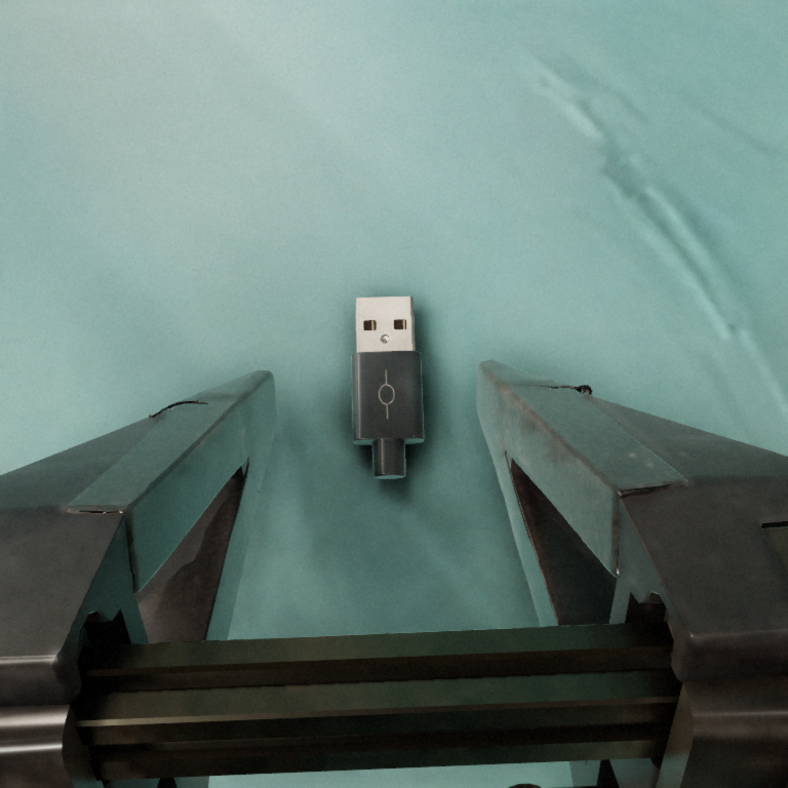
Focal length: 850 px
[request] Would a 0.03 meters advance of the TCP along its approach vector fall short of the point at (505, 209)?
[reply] Yes.
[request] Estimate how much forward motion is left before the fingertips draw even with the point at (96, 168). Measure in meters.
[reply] Approximately 0.050 meters.
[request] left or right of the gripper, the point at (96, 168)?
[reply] Left.
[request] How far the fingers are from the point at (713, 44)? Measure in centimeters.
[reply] Approximately 11.5 centimeters.
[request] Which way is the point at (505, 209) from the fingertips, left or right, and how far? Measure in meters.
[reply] Right 0.029 meters.
